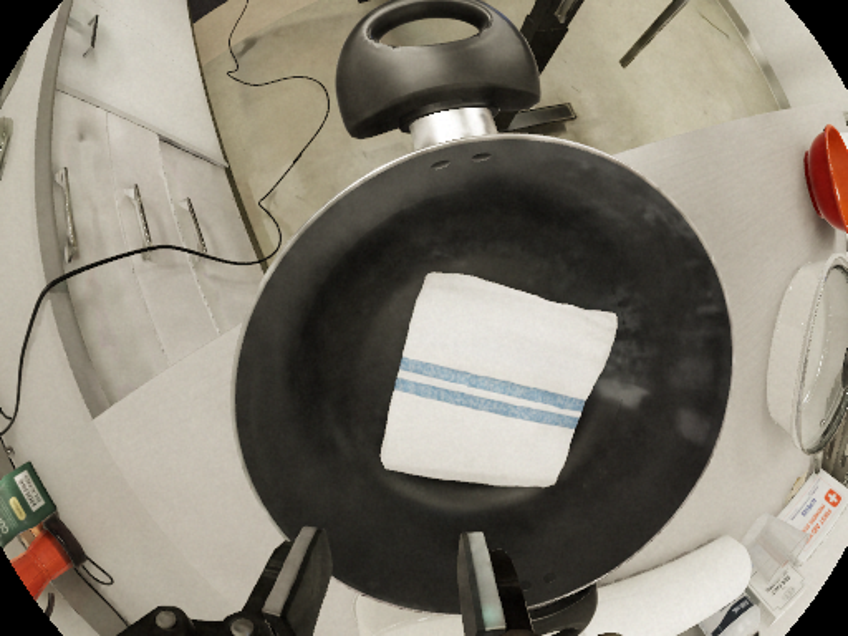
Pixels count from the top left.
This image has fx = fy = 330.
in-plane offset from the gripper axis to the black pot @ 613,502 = Right by 140 mm, down by 65 mm.
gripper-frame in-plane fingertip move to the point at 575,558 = Right by 107 mm, down by 91 mm.
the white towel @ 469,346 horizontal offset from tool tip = Right by 39 mm.
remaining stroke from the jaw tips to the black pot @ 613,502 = 84 mm.
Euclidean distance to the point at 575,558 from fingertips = 154 mm.
